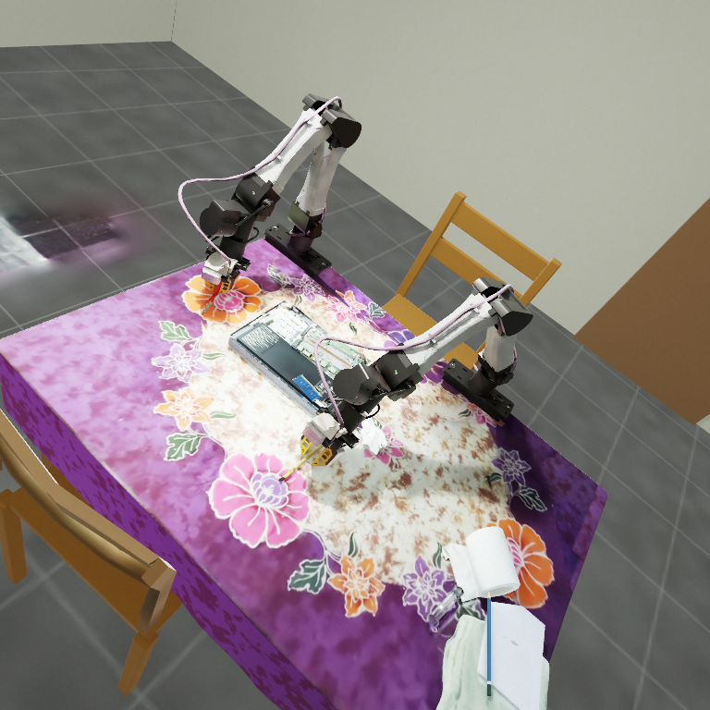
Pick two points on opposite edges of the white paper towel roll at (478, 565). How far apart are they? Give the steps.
Actual size ≈ 11.4 cm
Edge pixels: (454, 574), (511, 555)
Size in pixels = √((511 - 454)² + (574 - 555)²) = 60 px
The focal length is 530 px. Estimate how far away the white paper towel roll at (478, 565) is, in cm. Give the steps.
Distance from the camera = focal length × actual size / size in pixels = 530 × 11.4 / 60 = 100.7 cm
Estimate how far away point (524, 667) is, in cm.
89.9
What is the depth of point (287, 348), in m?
1.19
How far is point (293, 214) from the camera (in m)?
1.36
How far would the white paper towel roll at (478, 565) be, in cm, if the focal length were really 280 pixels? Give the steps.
Distance from the camera = focal length × actual size / size in pixels = 280 × 11.4 / 60 = 53.2 cm
